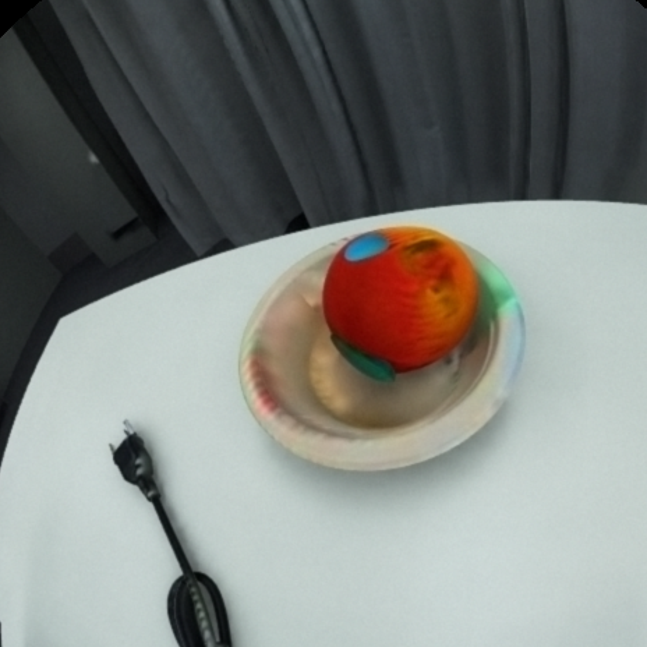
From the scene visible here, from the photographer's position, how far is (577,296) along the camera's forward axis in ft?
0.591

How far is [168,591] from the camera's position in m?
0.141

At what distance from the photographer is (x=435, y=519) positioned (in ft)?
0.432

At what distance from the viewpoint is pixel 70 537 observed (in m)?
0.186

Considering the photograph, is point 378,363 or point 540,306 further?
point 540,306

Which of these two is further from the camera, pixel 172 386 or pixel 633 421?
pixel 172 386

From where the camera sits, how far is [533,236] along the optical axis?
0.227m

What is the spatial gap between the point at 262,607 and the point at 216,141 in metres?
1.616

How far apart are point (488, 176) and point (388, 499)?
1.320 metres

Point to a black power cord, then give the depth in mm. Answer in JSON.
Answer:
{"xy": [184, 625], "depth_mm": 116}

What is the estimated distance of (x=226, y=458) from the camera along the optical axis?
191 millimetres

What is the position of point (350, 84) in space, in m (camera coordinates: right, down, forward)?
(0.094, -0.973, 1.079)

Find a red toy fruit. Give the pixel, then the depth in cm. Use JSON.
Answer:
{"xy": [410, 311], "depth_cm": 13.6}

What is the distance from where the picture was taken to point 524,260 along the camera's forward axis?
0.702ft

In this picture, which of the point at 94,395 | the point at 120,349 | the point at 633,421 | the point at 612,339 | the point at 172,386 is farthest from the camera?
the point at 120,349

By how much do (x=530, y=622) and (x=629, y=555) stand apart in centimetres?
6.2

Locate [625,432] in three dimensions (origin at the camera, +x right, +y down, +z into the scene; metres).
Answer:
(0.167, 0.053, 0.117)

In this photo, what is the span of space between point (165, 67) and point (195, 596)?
5.355ft

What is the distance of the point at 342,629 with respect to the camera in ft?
0.354
